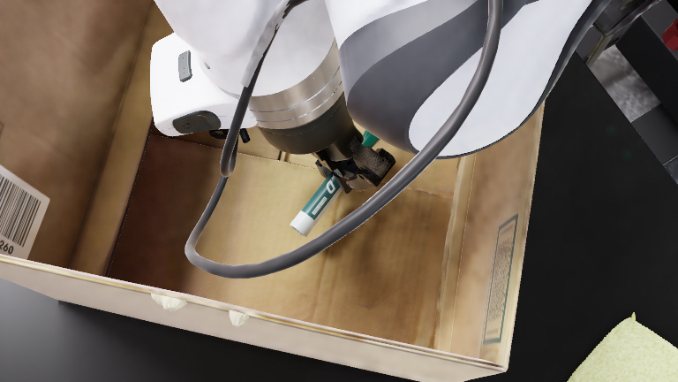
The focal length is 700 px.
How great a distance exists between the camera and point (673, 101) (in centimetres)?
130.8

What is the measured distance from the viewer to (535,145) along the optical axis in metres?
0.394

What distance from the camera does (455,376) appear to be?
1.452ft

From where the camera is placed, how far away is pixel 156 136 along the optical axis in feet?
2.157

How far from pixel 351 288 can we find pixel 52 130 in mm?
285

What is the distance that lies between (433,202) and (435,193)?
0.012 m

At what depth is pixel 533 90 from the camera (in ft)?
0.982

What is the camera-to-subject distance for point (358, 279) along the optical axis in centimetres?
62.6

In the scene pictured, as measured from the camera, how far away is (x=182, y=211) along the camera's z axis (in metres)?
0.639

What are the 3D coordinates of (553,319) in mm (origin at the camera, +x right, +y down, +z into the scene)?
(194, 116, 627)

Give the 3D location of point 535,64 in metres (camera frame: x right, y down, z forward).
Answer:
(0.081, -0.052, 0.286)

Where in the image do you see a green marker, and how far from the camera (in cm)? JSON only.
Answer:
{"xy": [305, 227], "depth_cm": 59.5}

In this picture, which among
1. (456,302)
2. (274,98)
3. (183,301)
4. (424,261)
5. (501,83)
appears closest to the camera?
(501,83)

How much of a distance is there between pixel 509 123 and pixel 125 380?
0.444 m

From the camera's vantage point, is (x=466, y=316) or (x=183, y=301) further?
(x=466, y=316)

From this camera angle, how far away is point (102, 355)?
616 millimetres

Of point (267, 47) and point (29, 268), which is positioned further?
point (29, 268)

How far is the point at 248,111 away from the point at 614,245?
15.62 inches
